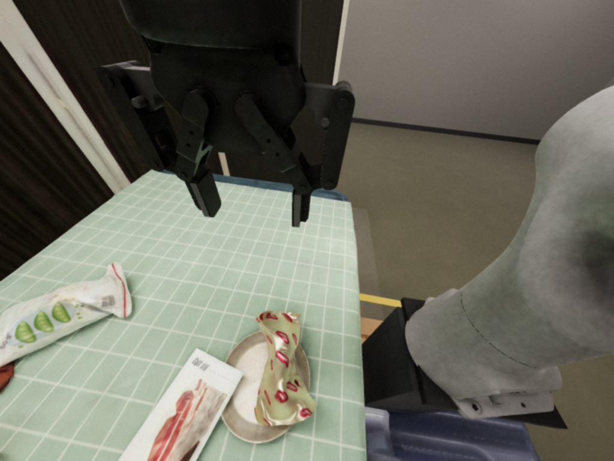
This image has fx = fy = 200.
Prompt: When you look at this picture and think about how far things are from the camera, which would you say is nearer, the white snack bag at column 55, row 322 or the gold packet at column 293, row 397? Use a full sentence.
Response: Comparing the white snack bag at column 55, row 322 with the gold packet at column 293, row 397, the nearer to the camera is the gold packet.

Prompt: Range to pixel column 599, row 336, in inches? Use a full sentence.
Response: In this image, the depth of pixel column 599, row 336 is roughly 7 inches.

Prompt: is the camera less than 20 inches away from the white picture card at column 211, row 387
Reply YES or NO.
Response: YES.

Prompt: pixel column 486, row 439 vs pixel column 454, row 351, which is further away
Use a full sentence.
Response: Of pixel column 486, row 439 and pixel column 454, row 351, the more distant from the viewpoint is pixel column 486, row 439.

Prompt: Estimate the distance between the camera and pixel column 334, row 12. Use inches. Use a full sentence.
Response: The camera's distance to pixel column 334, row 12 comes out to 27 inches.

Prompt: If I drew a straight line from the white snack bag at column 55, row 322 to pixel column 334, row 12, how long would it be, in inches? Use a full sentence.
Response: The direct distance between the white snack bag at column 55, row 322 and pixel column 334, row 12 works out to 43 inches.

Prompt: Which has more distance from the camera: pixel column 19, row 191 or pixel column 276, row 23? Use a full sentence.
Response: Of pixel column 276, row 23 and pixel column 19, row 191, the camera is farther from pixel column 19, row 191.

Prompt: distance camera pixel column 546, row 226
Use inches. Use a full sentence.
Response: Along the camera's viewing axis, pixel column 546, row 226 is 7 inches out.

